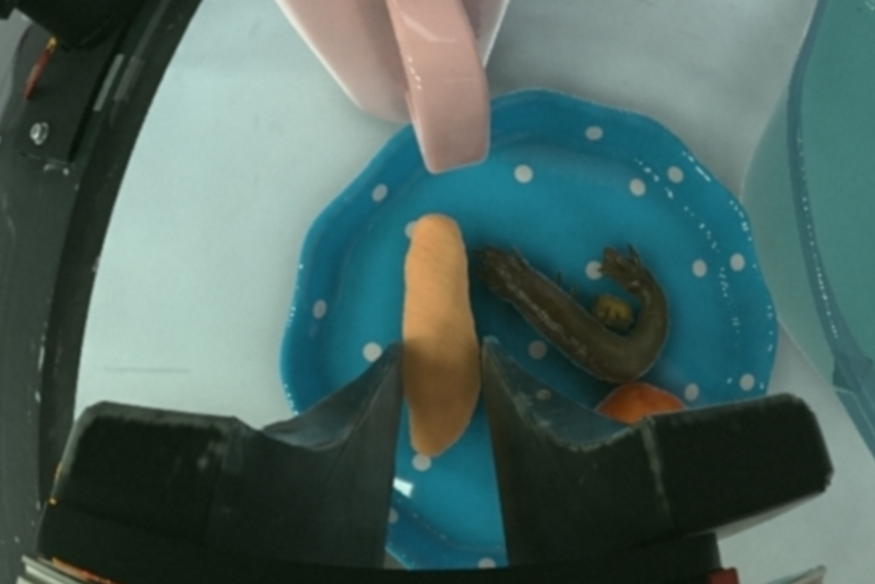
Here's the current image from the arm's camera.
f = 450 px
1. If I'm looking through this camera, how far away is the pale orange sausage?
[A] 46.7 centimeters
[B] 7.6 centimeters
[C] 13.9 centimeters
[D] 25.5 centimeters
[C] 13.9 centimeters
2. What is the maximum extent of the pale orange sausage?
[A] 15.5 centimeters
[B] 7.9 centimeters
[B] 7.9 centimeters
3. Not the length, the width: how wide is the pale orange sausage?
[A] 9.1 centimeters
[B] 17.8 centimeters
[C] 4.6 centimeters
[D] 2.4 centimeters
[D] 2.4 centimeters
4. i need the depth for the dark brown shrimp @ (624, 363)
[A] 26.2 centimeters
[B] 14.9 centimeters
[B] 14.9 centimeters
